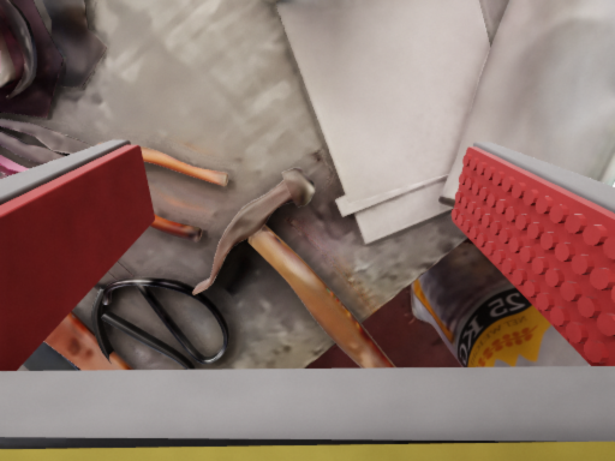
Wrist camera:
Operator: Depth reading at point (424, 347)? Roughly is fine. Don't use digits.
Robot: forty-seven inches
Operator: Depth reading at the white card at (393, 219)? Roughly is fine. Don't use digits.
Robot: twelve inches
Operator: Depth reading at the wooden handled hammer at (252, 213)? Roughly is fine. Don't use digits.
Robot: ten inches
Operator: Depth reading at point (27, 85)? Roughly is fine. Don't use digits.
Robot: ten inches
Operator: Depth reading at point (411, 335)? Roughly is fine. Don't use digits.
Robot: forty-seven inches
